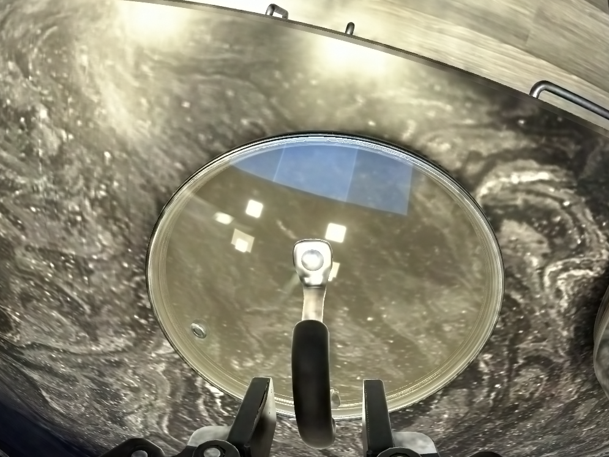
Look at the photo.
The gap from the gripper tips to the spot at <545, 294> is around 0.129 meters.
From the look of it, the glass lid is 0.139 meters from the camera.
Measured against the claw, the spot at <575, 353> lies right.
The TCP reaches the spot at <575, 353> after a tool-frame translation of 0.158 meters to the right, 0.038 meters down and 0.073 meters forward.
